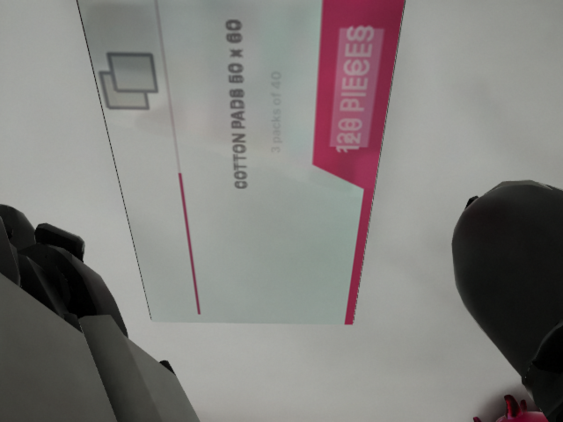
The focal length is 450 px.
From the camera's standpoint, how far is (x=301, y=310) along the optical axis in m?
0.173

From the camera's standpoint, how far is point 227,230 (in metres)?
0.150

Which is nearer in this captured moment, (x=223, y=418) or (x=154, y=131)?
(x=154, y=131)

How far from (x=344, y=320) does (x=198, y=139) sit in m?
0.091

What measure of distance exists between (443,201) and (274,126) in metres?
0.123

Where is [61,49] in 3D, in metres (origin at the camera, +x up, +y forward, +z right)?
(0.063, 0.178, -0.086)

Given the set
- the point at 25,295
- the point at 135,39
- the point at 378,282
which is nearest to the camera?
the point at 25,295

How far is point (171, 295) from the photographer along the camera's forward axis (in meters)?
0.168

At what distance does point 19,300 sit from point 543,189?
90mm

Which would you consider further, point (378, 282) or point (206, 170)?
point (378, 282)

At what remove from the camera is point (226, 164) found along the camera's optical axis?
0.443 ft

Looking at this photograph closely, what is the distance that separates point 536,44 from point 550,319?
14.4 centimetres

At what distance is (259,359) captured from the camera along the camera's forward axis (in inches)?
11.52

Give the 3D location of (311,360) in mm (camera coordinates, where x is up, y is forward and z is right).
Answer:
(-97, 293, 20)

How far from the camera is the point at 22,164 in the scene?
0.208 metres

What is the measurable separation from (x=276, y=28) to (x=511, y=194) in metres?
0.067

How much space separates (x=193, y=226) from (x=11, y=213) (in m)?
0.058

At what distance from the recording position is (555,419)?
0.253 ft

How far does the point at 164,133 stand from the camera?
0.129 metres

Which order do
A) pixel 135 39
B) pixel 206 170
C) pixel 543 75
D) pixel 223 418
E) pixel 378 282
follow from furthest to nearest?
pixel 223 418, pixel 378 282, pixel 543 75, pixel 206 170, pixel 135 39

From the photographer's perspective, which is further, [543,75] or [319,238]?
[543,75]

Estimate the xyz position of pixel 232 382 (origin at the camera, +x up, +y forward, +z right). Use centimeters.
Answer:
(-11.7, 30.8, -3.3)

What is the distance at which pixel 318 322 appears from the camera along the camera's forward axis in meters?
0.176
